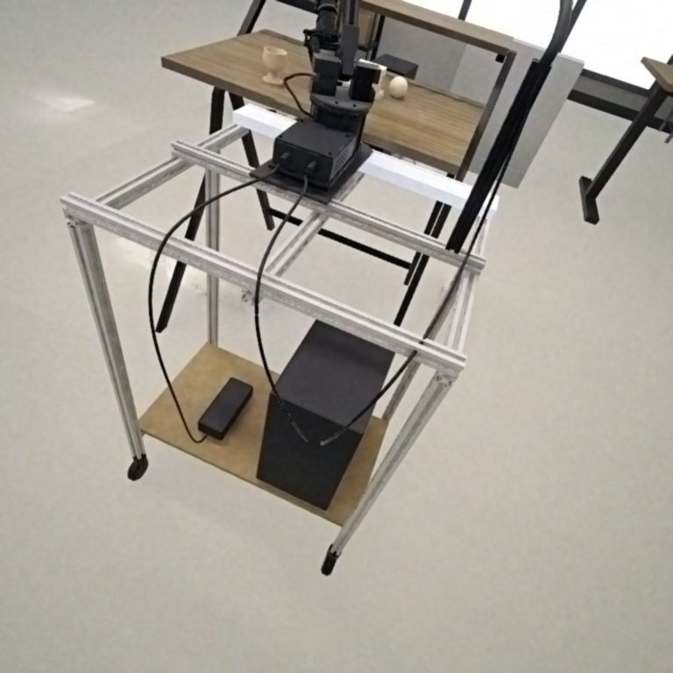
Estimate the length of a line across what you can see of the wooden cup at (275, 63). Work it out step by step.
Actual size ≈ 7.2 cm
Edge pixels: (275, 47), (275, 85)
Size in the image = 85 − 47 = 38 px
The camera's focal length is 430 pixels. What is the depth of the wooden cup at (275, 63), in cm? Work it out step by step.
Distance from the camera = focal length × actual size / size in the image = 430 × 7.2 / 38 = 81.5 cm
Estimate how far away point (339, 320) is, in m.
0.47
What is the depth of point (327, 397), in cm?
67.1
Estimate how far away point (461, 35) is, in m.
0.98
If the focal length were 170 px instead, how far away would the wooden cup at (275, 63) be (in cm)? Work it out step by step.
Distance from the camera = focal length × actual size / size in the image = 170 × 7.2 / 38 = 32.2 cm
